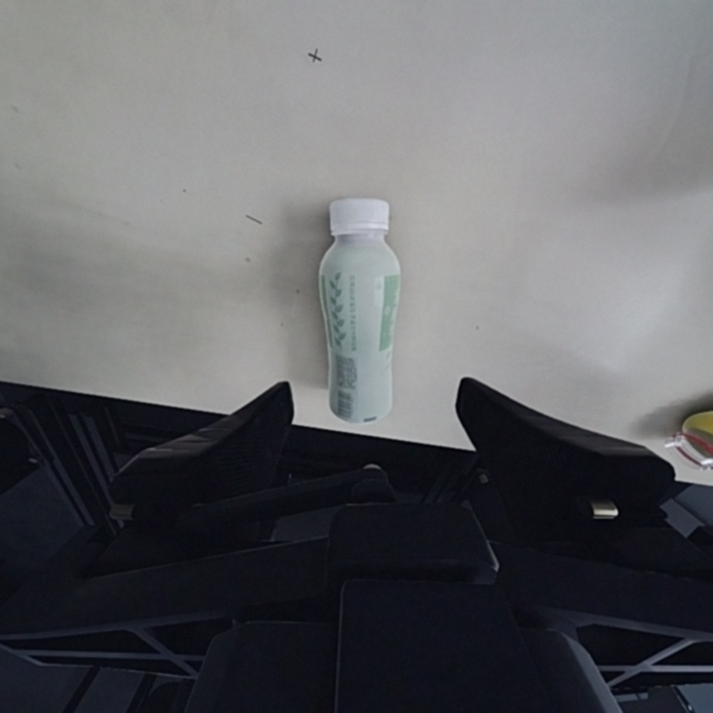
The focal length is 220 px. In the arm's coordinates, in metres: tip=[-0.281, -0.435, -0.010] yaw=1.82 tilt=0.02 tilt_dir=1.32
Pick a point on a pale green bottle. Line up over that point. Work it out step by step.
Pale green bottle: at (350, 281)
Where the gripper would land: (369, 356)
Gap right in the picture ≈ -0.013 m
Gap up in the picture ≈ 0.056 m
Picture right, in the arm's axes = (cos(yaw), sin(yaw)) = (cos(1.82), sin(1.82)) = (-0.247, 0.969)
Picture up, in the arm's axes = (-sin(yaw), cos(yaw)) = (-0.969, -0.247)
Move = gap right × picture right + gap up × picture up = -0.013 × (-0.247, 0.969) + 0.056 × (-0.969, -0.247) = (-0.051, -0.026) m
Target = tip + move = (-0.281, -0.435) + (-0.051, -0.026) = (-0.332, -0.461) m
Length of the move = √((-0.051)² + (-0.026)²) = 0.057 m
Lined up already (within 0.02 m)? 0.057 ≥ 0.02, so no
